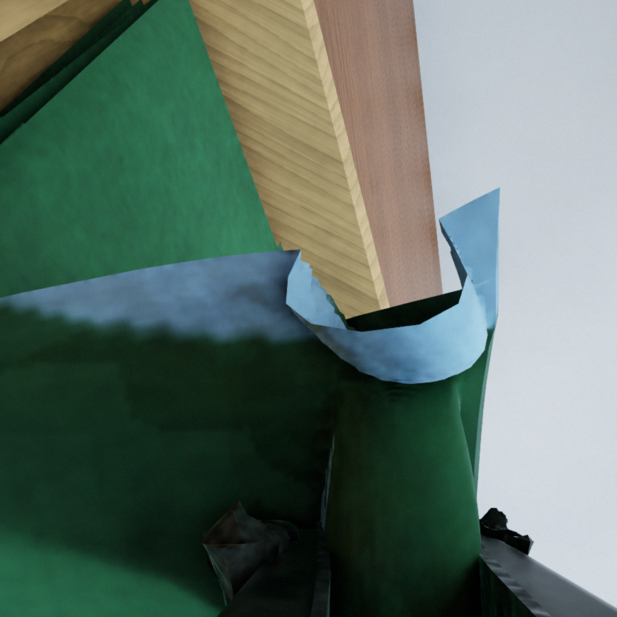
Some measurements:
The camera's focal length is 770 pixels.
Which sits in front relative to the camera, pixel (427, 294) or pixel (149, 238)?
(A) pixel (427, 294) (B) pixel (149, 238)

B

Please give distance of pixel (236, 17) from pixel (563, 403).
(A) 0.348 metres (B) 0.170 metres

A

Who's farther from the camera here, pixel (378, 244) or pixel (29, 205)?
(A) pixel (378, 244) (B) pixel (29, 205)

A

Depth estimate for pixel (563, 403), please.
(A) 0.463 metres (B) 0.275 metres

A

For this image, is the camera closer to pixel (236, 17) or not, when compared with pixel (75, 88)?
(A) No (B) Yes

A

